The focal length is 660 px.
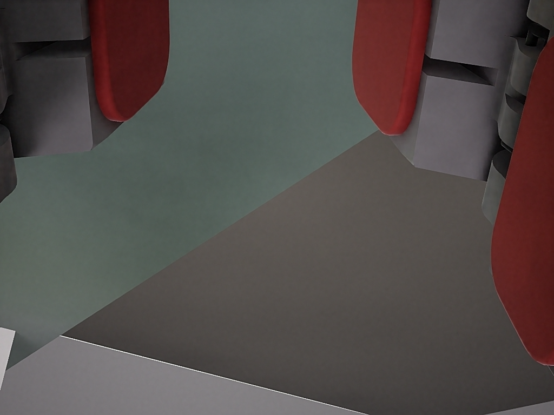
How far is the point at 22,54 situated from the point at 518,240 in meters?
0.07

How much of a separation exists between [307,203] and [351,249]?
287mm

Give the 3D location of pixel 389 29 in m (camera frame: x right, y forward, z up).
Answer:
(0.019, 0.110, 0.030)

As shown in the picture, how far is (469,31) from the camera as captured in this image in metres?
0.10

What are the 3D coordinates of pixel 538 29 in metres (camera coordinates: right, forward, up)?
(0.035, 0.088, 0.024)

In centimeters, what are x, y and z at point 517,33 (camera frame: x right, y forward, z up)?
(3.4, 9.5, 2.5)

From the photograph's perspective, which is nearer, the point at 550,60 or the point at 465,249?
the point at 550,60

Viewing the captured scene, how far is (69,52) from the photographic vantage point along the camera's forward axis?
0.335 ft

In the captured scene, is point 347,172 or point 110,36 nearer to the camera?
point 110,36

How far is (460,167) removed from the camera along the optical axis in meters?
0.11

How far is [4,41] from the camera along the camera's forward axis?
0.312 feet

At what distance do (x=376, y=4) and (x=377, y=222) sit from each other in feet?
5.61

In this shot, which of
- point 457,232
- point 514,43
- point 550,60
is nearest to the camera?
point 550,60

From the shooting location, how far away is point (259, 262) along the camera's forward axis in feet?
6.71

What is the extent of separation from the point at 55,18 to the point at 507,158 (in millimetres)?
70

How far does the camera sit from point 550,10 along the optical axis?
0.264 ft

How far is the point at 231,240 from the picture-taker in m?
1.93

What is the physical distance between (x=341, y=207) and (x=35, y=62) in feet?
5.44

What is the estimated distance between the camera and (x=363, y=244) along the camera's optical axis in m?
1.91

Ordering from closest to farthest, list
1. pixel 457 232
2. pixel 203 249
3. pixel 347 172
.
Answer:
pixel 347 172 < pixel 457 232 < pixel 203 249

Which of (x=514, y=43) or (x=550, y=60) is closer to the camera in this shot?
(x=550, y=60)

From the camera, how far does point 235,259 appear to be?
203.0 centimetres

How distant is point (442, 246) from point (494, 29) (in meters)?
1.87
